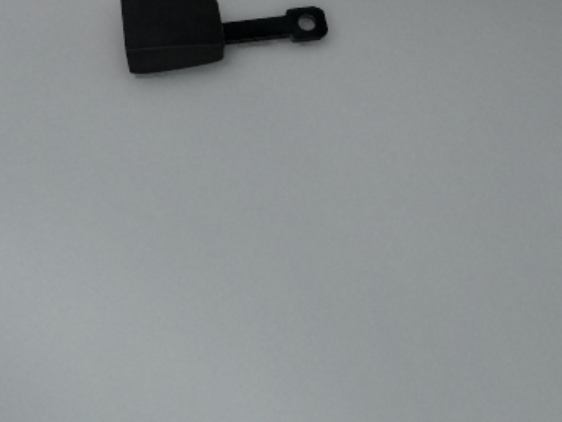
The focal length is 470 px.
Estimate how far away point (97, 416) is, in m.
0.295
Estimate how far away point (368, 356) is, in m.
0.307
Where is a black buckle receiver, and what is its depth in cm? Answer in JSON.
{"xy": [167, 26], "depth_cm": 33.7}
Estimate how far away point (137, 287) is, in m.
0.317
